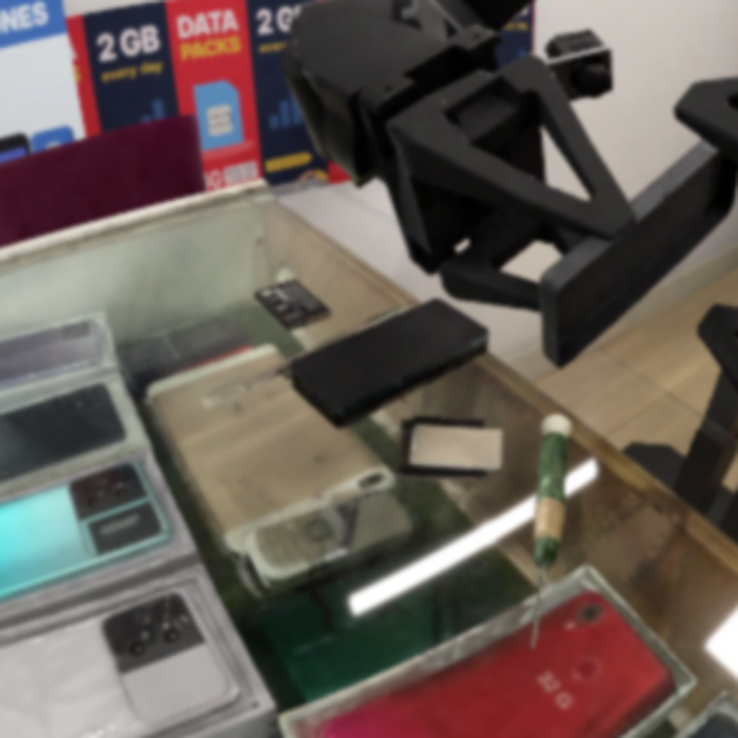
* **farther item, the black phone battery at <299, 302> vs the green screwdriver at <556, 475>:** black phone battery
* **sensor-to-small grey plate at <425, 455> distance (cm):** 30.3
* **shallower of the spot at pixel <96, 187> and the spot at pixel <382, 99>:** spot at pixel <382, 99>
